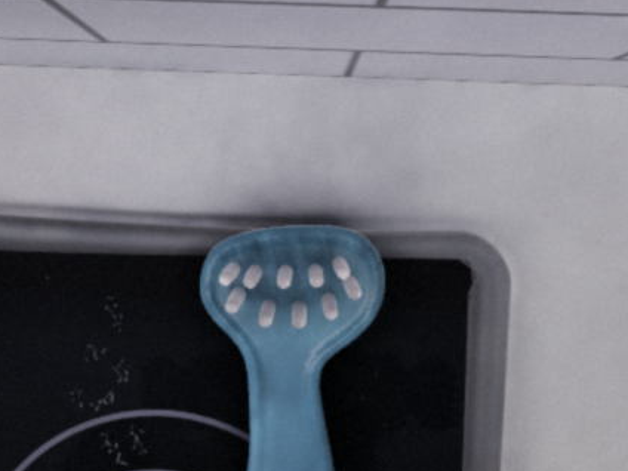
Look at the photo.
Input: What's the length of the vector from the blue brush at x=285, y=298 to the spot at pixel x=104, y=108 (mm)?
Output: Just about 64 mm.
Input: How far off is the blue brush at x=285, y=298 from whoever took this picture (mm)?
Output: Somewhere near 179 mm.
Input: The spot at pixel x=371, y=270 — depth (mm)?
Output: Around 179 mm.
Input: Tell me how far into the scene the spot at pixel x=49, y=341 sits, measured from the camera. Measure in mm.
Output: I'd say 185 mm.
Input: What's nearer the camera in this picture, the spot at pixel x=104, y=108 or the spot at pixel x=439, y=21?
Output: The spot at pixel x=439, y=21 is closer.
